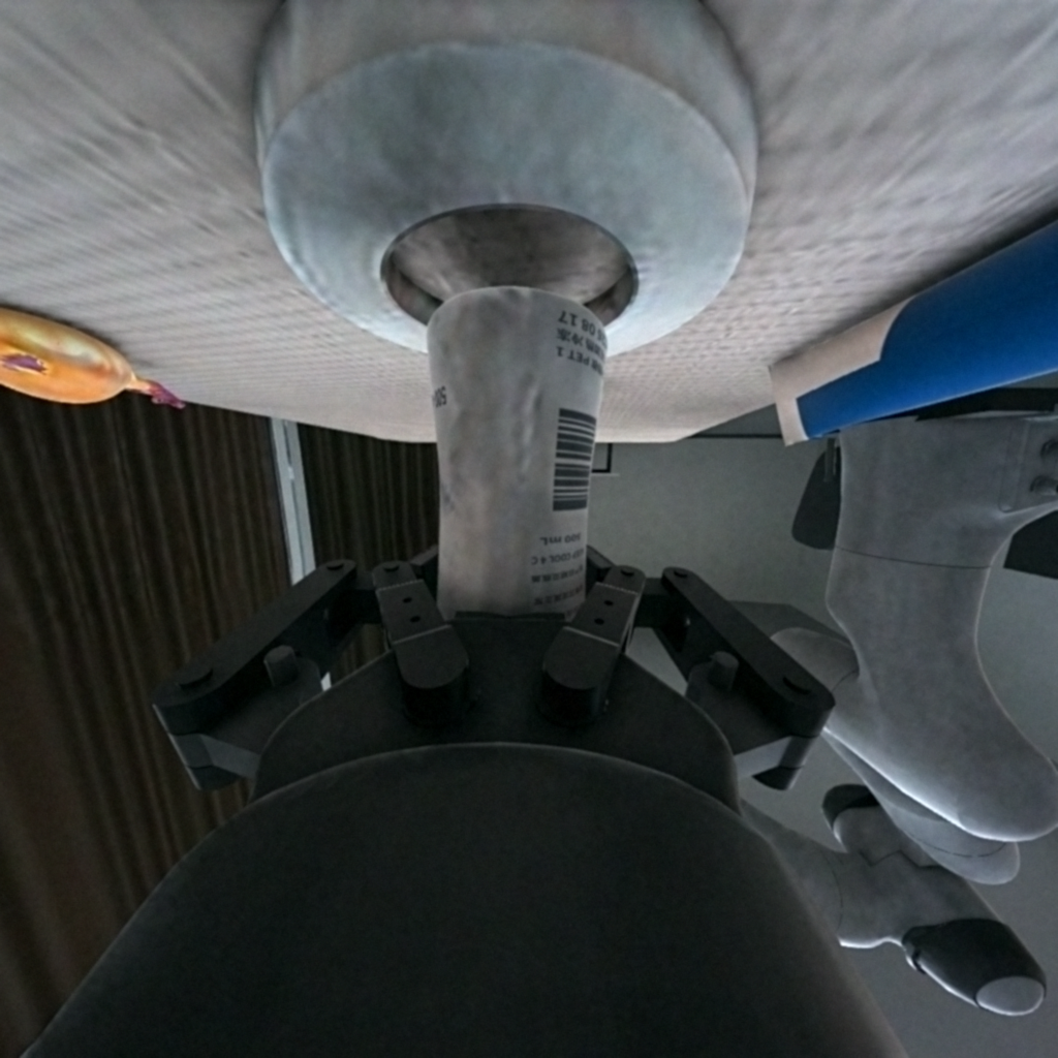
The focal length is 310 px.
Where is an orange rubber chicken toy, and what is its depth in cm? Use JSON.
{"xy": [34, 368], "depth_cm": 14.3}
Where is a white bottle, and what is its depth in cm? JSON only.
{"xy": [514, 458], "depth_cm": 8.6}
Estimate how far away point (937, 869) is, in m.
0.414
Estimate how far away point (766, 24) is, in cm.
4.8
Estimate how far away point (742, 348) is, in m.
0.170
